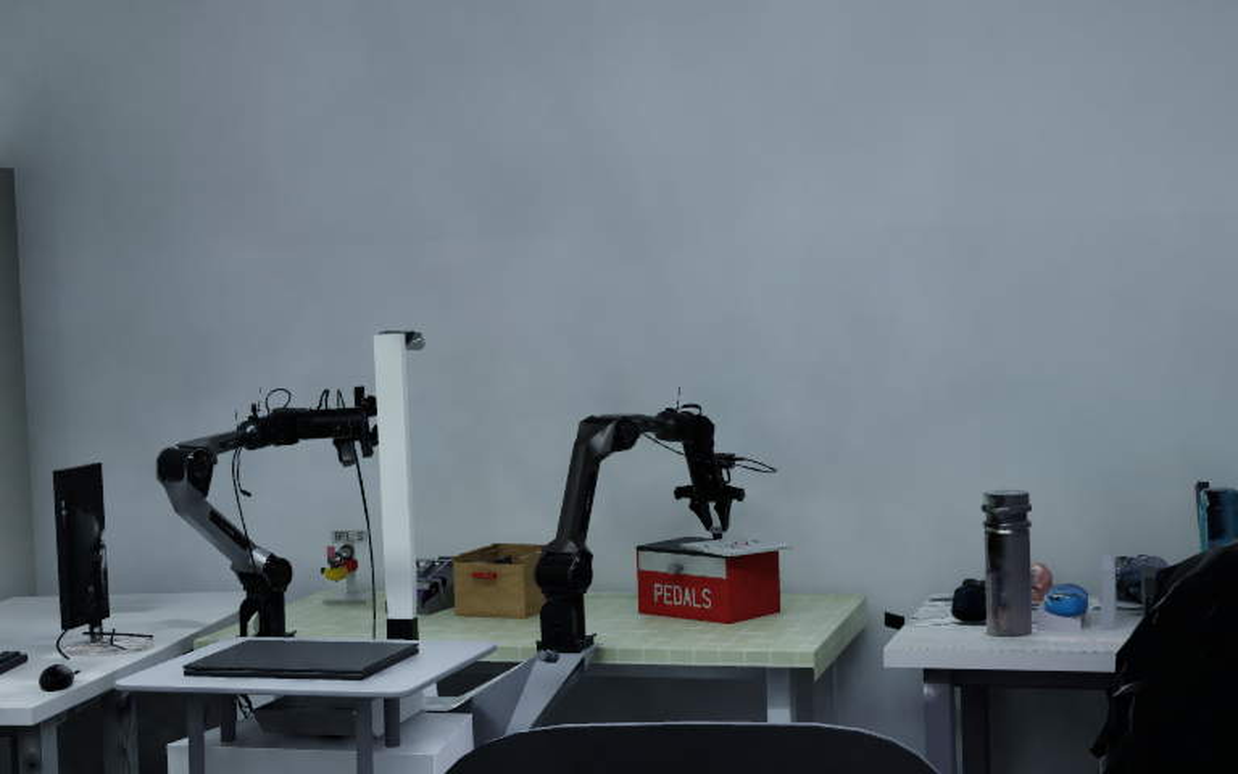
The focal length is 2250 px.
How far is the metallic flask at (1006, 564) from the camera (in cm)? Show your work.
True size ≈ 26.3 cm
Edge pixels: (1006, 490), (1006, 636)
Size in pixels = 636 - 490 = 146 px
Distance = focal length * true size / size in pixels = 2250 * 26.3 / 146 = 405.3 cm
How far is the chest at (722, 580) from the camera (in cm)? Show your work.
True size ≈ 28.3 cm
Edge pixels: (637, 580), (779, 580)
Size in pixels = 779 - 637 = 142 px
Distance = focal length * true size / size in pixels = 2250 * 28.3 / 142 = 448.4 cm
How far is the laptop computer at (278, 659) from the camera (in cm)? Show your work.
True size ≈ 33.4 cm
Edge pixels: (200, 658), (401, 661)
Size in pixels = sqrt((401 - 200)^2 + (661 - 658)^2) = 201 px
Distance = focal length * true size / size in pixels = 2250 * 33.4 / 201 = 373.9 cm
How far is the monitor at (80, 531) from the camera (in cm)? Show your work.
True size ≈ 29.9 cm
Edge pixels: (77, 466), (85, 623)
Size in pixels = sqrt((85 - 77)^2 + (623 - 466)^2) = 157 px
Distance = focal length * true size / size in pixels = 2250 * 29.9 / 157 = 428.5 cm
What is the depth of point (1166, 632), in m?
3.57
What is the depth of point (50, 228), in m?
5.05
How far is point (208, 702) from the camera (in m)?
5.02
